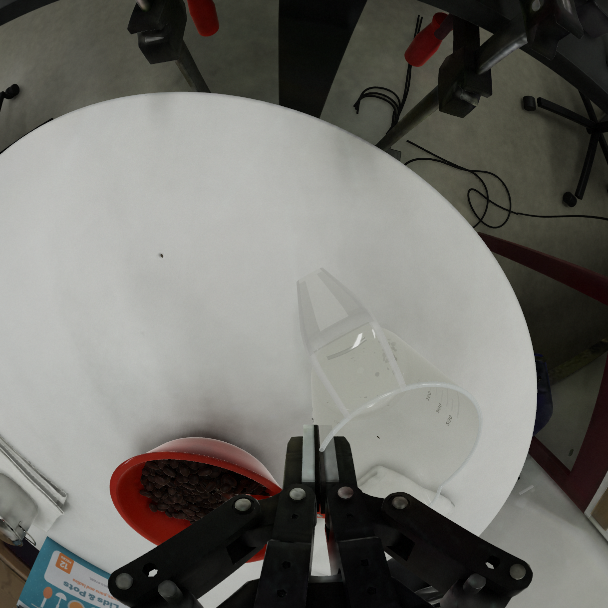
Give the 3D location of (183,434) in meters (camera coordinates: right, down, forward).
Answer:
(-0.105, 0.113, 0.237)

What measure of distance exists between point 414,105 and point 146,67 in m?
0.915

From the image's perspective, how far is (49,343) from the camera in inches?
8.08

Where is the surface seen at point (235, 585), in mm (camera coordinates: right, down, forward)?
(-109, 440, 330)

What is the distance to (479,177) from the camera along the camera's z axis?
90.3 centimetres

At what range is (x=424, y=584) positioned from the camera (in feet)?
0.866

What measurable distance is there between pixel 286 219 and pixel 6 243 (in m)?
0.251

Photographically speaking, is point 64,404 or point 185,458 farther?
point 64,404

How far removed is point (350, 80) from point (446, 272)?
2.975 feet

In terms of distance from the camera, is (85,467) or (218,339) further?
(85,467)

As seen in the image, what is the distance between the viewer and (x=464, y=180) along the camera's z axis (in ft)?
2.998

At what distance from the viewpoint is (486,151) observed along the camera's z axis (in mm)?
887

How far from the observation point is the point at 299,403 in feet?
0.773

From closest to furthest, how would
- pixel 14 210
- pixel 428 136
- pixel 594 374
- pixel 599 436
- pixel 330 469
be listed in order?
pixel 330 469
pixel 14 210
pixel 599 436
pixel 428 136
pixel 594 374

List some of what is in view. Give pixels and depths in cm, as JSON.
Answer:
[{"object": "swivel chair", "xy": [591, 129], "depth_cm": 74.9}, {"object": "steel small pot", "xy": [16, 494], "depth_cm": 22.3}, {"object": "bowl", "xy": [206, 452], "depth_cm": 19.3}, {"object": "clear measuring cup", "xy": [400, 411], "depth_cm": 19.2}]

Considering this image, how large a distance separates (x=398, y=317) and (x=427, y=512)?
6.20 inches

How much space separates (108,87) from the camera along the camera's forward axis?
2.373ft

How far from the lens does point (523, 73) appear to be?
2.594ft
